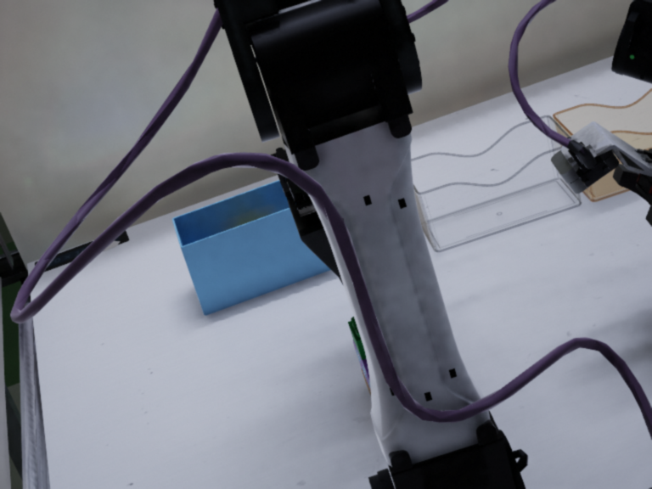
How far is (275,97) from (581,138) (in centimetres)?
40.0

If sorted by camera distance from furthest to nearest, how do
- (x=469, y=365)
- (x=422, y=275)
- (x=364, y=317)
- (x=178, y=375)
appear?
1. (x=178, y=375)
2. (x=469, y=365)
3. (x=422, y=275)
4. (x=364, y=317)

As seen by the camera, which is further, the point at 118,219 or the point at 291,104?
the point at 291,104

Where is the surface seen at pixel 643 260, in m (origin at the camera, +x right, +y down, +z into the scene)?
(0.285, 0.014, 1.130)

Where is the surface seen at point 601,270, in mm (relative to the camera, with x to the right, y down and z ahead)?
(248, 23, 1134)

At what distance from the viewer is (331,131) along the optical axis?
2.203ft

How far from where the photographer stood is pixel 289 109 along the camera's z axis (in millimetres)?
643

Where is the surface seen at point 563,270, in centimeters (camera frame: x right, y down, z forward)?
(21.6, 2.4, 115.1)

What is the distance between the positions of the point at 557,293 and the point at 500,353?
0.094 m

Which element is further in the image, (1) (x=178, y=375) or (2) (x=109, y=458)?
(1) (x=178, y=375)

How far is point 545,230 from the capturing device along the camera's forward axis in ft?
4.003

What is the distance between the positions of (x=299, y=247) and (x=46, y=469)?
32.0cm

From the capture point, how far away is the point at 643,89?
56.26 inches

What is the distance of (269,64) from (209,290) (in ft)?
2.048

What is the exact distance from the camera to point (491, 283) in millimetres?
1165

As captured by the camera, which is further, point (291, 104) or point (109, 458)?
point (109, 458)

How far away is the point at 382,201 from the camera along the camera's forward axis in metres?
0.666

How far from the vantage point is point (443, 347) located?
2.286ft

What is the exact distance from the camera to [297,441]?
1.036 m

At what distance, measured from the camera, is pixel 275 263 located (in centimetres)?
124.5

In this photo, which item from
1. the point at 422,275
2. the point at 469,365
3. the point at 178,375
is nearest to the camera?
the point at 422,275

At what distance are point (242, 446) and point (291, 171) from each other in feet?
1.732

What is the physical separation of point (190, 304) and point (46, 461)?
0.230 metres
